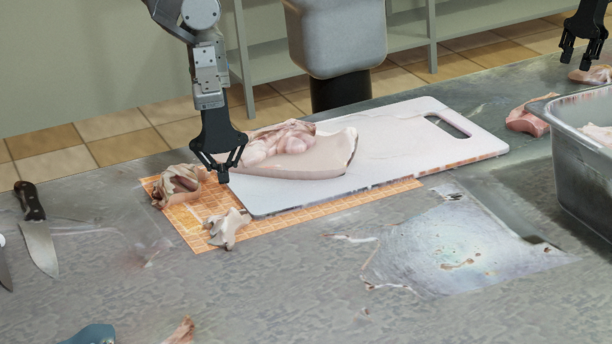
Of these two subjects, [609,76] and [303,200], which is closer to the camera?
[303,200]

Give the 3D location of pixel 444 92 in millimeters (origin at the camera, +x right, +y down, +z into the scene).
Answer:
(267, -152, 1971)

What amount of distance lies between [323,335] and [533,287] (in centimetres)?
28.4

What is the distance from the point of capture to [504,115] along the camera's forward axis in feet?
6.055

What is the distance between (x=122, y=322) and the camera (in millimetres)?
1351

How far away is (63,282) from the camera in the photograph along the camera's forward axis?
146.1 centimetres

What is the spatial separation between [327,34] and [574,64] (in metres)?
0.497

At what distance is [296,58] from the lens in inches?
81.75

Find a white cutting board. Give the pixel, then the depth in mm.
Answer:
(396, 137), 1779 mm

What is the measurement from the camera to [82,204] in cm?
168.2

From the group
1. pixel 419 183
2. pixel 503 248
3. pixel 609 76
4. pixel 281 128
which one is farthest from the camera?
pixel 609 76

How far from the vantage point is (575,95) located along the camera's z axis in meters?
1.497

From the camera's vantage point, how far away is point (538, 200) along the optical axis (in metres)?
1.546

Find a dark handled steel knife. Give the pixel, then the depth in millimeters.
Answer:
[29, 193], 1690 millimeters

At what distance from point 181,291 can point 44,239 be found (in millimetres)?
287

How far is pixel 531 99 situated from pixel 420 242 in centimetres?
55.5

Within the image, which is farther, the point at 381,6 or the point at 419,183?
the point at 381,6

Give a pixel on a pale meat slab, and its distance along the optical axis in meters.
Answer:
[326,160], 1.675 meters

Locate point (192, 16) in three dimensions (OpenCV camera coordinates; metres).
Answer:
(-0.167, -0.228, 1.501)

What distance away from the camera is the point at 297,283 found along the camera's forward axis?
1398 millimetres
